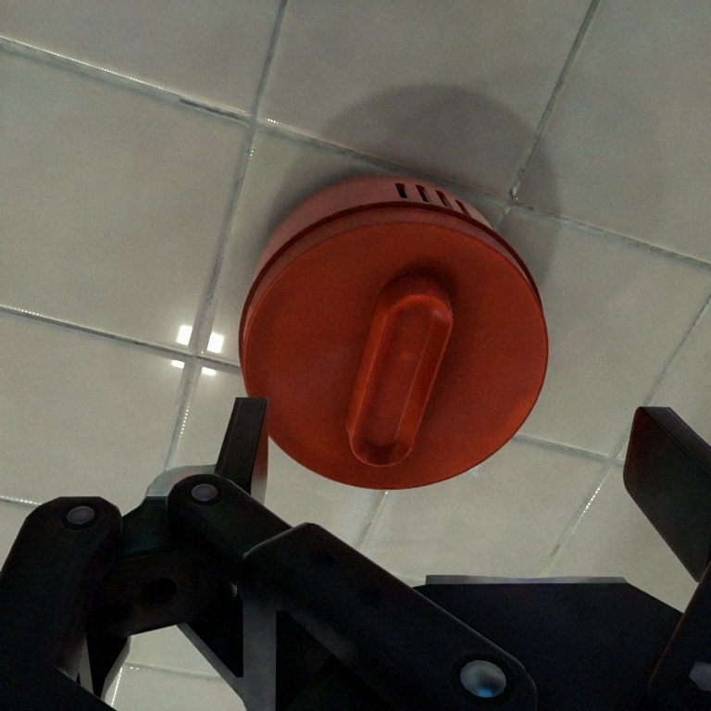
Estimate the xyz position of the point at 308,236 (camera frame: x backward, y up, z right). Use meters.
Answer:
(-0.253, 0.043, -0.017)

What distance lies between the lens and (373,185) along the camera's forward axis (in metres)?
0.277

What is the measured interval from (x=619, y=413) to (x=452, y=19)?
0.680 ft

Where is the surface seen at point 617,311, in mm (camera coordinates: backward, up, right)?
(-330, 21, 123)

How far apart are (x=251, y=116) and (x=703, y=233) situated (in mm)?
204

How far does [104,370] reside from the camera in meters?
0.330

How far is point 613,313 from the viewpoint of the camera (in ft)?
1.083

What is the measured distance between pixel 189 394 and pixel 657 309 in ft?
0.744

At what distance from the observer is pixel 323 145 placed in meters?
0.286

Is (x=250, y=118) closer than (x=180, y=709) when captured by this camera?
Yes

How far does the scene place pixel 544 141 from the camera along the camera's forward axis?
0.949 feet

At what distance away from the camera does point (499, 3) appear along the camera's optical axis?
263 mm

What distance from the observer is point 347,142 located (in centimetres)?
28.5

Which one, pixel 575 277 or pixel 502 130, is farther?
pixel 575 277

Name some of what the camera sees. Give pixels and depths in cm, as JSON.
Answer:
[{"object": "red round container", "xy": [394, 283], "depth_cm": 25.1}]

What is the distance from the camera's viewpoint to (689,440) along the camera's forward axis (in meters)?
0.145

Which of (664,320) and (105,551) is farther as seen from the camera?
(664,320)

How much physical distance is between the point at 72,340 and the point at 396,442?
0.519 ft
